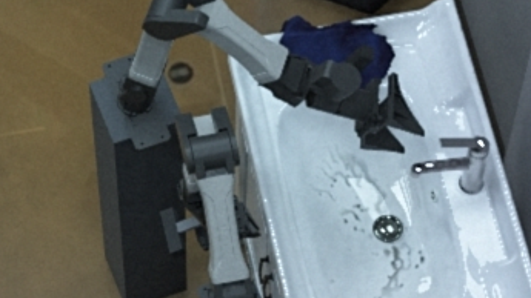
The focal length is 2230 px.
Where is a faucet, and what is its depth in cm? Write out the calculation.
Location: (465, 165)
Endpoints: (414, 163), (484, 174)
Span in the image = √((484 − 414)² + (174 − 163)²) = 71 px
True span ≈ 13.6 cm
Depth = focal length × true span / span in the image = 2230 × 13.6 / 71 = 427.2 cm
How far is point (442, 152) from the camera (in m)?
4.18
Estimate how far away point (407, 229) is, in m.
4.24
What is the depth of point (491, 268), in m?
4.05
